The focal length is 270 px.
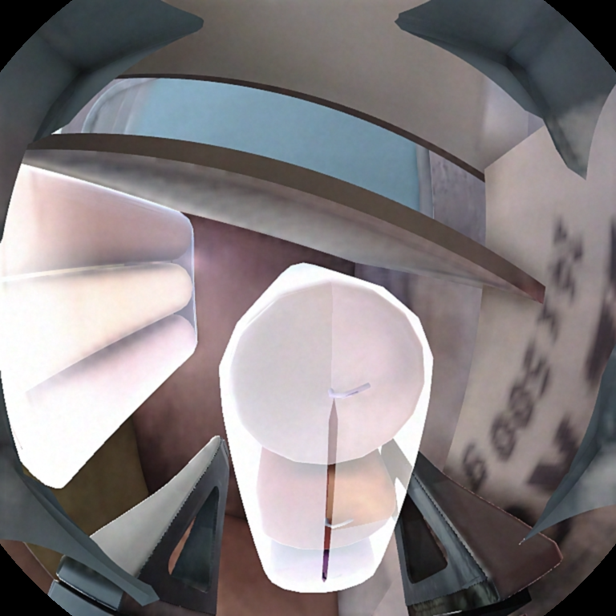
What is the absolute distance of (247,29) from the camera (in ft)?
0.16

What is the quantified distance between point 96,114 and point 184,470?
0.41 meters

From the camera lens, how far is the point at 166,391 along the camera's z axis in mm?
261

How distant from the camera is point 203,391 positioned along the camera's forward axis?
0.26 meters

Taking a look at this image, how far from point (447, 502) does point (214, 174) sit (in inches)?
3.49

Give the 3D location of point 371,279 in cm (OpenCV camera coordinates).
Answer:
(4.7, -2.1, 19.1)

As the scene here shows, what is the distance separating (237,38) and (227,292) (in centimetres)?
21.3

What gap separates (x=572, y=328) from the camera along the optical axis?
0.04 metres

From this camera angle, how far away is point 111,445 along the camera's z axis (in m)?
0.20

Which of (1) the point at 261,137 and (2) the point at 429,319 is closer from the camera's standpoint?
(2) the point at 429,319

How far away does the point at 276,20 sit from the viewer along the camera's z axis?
0.05m

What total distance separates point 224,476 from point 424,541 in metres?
0.08

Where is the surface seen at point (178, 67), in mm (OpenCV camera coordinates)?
(-40, -74, 51)

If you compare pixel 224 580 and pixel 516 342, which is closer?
pixel 516 342

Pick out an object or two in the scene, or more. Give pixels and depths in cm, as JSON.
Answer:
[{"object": "pack", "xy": [304, 484], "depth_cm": 5.8}]

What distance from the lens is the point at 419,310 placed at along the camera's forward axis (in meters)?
0.12

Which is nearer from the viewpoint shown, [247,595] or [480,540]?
[480,540]

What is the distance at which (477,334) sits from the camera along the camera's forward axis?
0.06 metres
